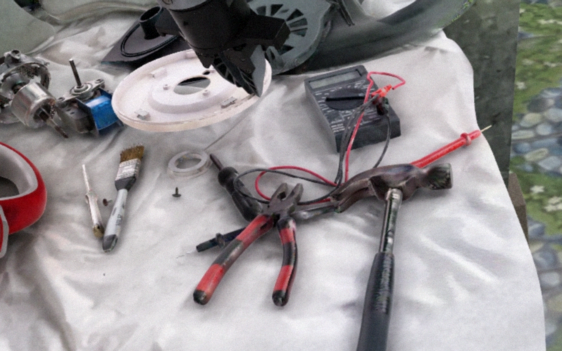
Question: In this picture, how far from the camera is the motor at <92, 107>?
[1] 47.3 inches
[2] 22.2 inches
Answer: [1] 47.3 inches

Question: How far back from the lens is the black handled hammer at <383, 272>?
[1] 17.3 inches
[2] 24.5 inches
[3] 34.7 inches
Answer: [3] 34.7 inches

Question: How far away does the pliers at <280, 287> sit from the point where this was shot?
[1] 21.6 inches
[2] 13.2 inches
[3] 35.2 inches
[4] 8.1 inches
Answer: [3] 35.2 inches

